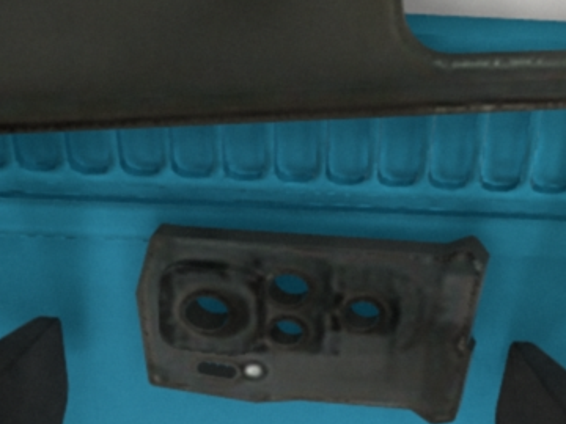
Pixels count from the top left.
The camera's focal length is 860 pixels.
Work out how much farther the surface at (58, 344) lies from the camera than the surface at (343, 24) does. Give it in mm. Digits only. 20
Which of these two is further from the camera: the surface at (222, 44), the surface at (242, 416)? surface at (242, 416)
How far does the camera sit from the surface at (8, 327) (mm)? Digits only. 124
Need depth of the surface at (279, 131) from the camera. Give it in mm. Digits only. 105
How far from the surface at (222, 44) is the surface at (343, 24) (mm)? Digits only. 14
